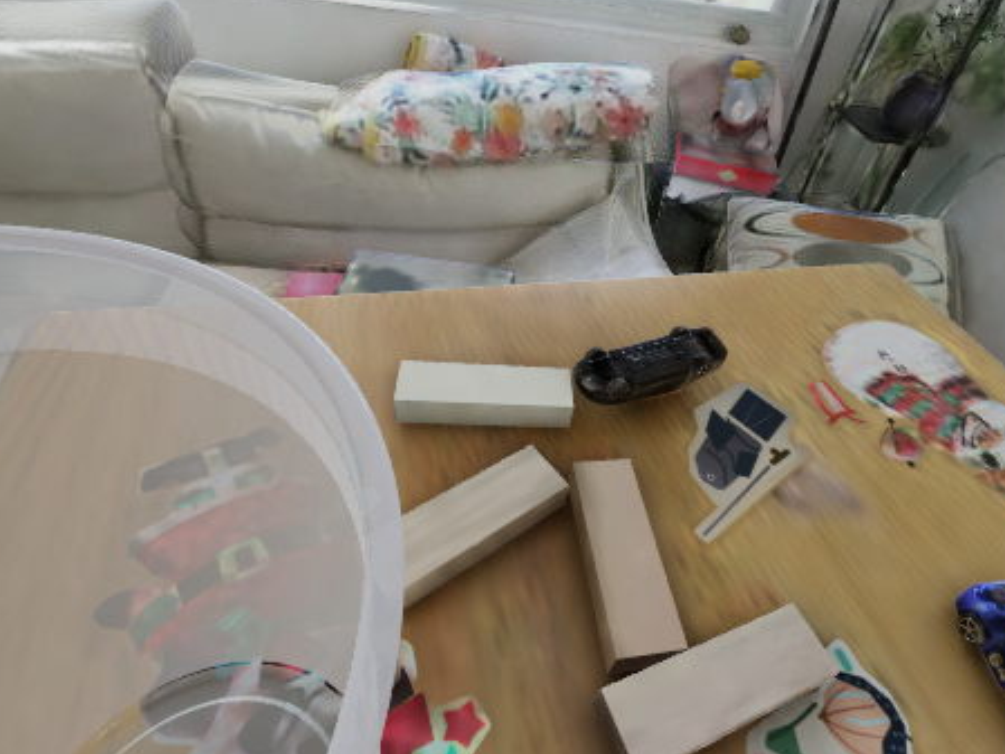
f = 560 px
farthest of the plush toy at <741, 95> and the wooden block at <533, 493>	The plush toy.
the flowered pillow at <551, 126> size along longest axis	28.0 inches.
measured distance the flowered pillow at <551, 126> to the wooden block at <533, 493>	45.1 inches.
the flowered pillow at <551, 126> span across	7.7 inches.
